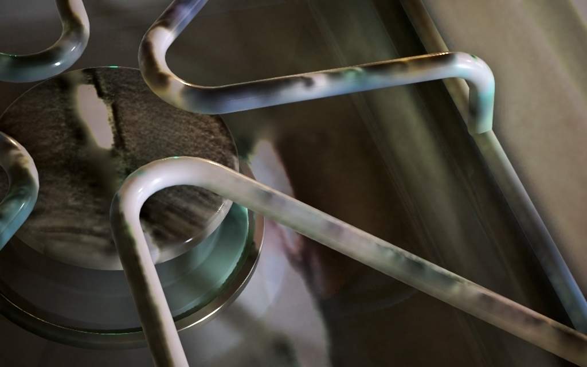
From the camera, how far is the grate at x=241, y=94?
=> 332mm
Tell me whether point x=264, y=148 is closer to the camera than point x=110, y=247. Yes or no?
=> No
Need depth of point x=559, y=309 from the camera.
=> 347mm
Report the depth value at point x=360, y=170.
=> 395mm
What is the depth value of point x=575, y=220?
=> 362mm
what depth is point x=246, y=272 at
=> 359mm
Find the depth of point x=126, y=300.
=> 345mm
